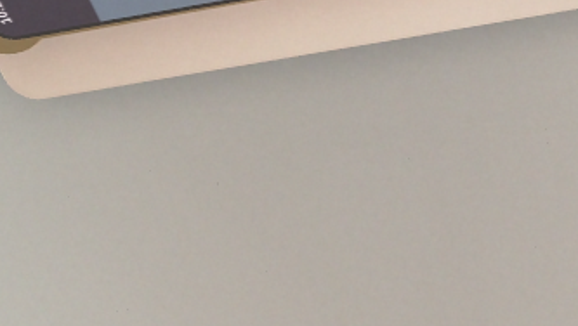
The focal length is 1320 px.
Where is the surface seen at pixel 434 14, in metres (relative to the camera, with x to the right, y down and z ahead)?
(0.038, -0.039, 0.344)

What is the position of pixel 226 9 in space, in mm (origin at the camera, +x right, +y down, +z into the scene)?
(-16, -40, 346)

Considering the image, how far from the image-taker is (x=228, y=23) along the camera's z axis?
0.349 m

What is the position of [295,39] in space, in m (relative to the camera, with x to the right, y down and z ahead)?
(0.002, -0.033, 0.352)

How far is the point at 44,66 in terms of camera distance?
0.362 metres

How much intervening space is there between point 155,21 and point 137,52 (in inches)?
0.47

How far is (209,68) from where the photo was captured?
0.360m

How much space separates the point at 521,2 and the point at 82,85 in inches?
4.76

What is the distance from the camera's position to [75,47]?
0.357 meters

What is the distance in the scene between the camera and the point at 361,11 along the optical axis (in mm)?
344

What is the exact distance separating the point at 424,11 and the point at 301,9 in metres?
0.032

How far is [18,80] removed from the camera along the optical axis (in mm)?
365

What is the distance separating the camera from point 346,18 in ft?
1.135

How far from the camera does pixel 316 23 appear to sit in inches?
13.69

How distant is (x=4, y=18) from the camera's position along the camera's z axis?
0.333 meters
